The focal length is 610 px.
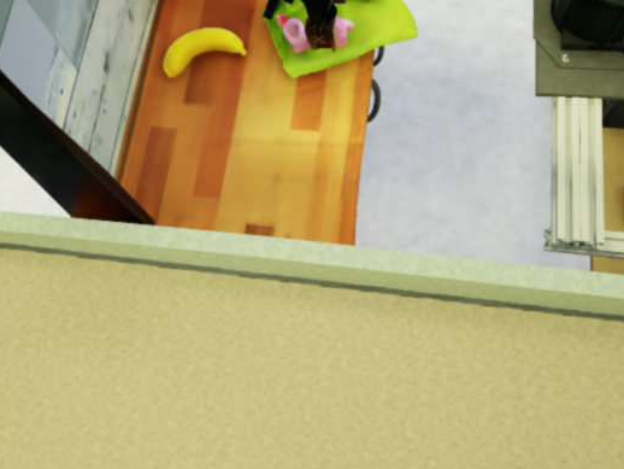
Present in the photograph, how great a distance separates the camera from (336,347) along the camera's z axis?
0.405 m

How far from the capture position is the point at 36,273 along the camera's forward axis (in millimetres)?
429

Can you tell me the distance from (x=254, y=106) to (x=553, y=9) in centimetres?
31.2

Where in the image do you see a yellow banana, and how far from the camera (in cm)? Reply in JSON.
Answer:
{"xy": [213, 41], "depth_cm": 63.5}

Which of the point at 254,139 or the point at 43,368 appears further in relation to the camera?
the point at 254,139

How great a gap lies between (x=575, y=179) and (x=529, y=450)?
295 mm

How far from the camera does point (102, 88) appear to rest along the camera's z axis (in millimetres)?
566

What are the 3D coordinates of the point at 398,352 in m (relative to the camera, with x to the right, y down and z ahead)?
(0.055, 0.077, 0.402)

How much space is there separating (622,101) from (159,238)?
2.572ft

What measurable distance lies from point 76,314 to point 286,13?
0.403 metres

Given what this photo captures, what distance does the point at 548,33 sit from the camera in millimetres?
624

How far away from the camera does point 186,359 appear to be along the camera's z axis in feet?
1.331

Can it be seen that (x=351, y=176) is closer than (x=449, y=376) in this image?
No

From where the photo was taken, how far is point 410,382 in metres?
0.396

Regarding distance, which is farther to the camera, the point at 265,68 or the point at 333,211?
the point at 265,68

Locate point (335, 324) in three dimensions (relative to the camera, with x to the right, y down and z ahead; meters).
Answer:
(0.015, 0.060, 0.409)

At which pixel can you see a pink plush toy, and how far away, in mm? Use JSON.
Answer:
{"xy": [296, 30], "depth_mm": 610}

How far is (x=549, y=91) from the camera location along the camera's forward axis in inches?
24.00

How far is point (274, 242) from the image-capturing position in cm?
39.1
